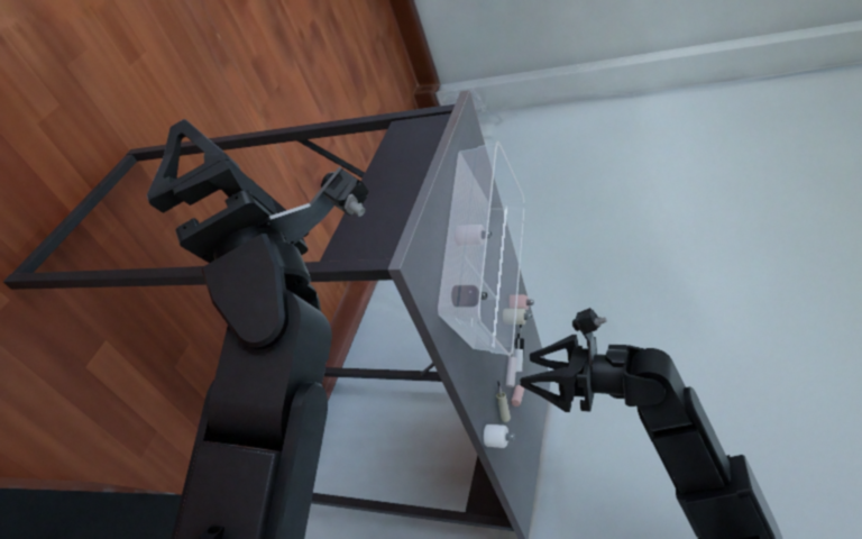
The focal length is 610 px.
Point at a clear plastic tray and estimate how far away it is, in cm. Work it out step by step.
Pixel: (486, 182)
Edge pixels: (474, 349), (490, 144)
Apparent span = √((490 - 474)² + (349 - 144)²) = 206 px
Actual span ≈ 30.3 cm
Depth = focal length · actual span / apparent span = 610 · 30.3 / 206 = 89.7 cm
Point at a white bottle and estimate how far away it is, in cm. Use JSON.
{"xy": [501, 439], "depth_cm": 97.8}
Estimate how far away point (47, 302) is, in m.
1.082
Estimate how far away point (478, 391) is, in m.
0.975
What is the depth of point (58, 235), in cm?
108.4
